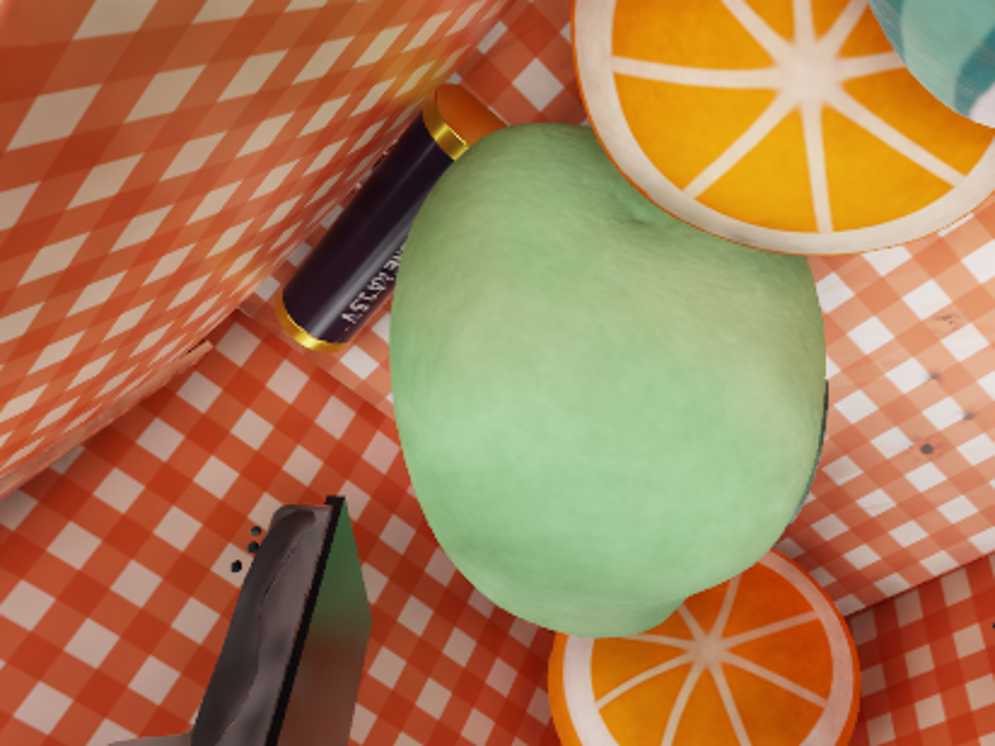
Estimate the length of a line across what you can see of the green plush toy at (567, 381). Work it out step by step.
True size ≈ 5.8 cm
Endpoints: (396, 279), (796, 517)
Size in pixels = √((796 − 396)² + (517 − 279)²) = 465 px
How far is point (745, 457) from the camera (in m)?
0.116
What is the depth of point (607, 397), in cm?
11.3
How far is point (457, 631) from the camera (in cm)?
18.7
